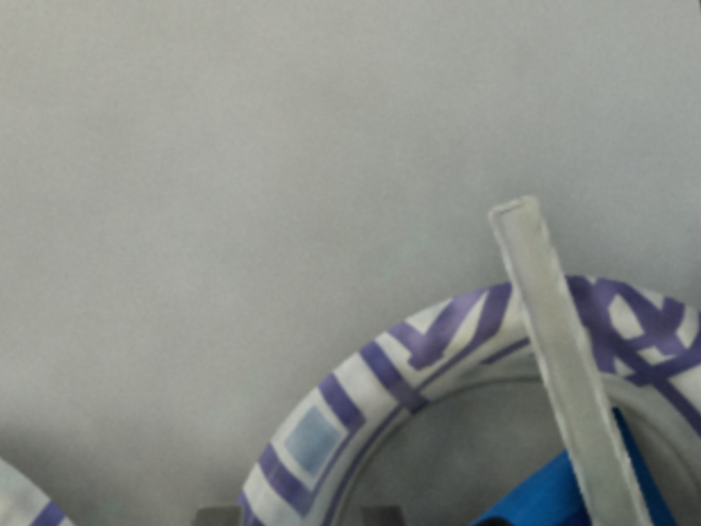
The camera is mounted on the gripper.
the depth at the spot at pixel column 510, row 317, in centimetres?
19.6 centimetres
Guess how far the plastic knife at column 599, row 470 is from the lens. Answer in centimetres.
20.4 centimetres
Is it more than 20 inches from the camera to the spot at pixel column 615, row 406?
No
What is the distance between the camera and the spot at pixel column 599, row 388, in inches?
7.8 inches
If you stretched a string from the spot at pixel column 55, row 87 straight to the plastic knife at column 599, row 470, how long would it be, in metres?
0.155 metres
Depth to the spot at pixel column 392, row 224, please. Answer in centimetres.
23.1 centimetres
